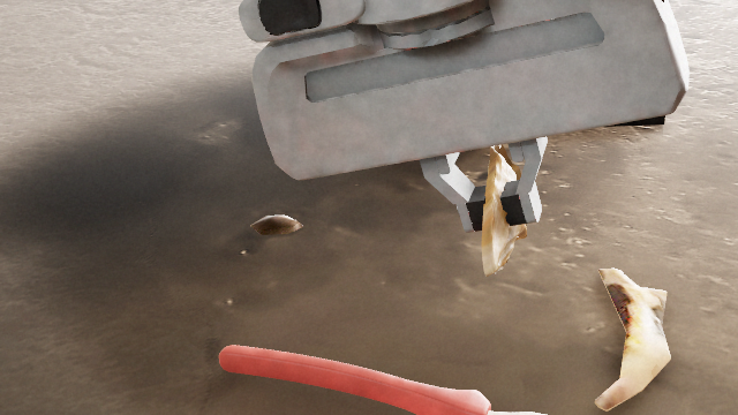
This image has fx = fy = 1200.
How far apart, point to point, are the point at (629, 1) and the jagged tapering shard @ (495, 261) in inches?
Answer: Around 5.3 in
How far does the small pebble @ (278, 227) lie from the point of view of this shot in inches?
Answer: Around 27.7 in
Quick one: depth of the point at (456, 401) in inches?
Answer: Around 20.8 in
Please determine how far apart the small pebble @ (278, 227) and the red handled pliers @ (271, 368) are. I need it in inches.
Answer: Around 5.9 in
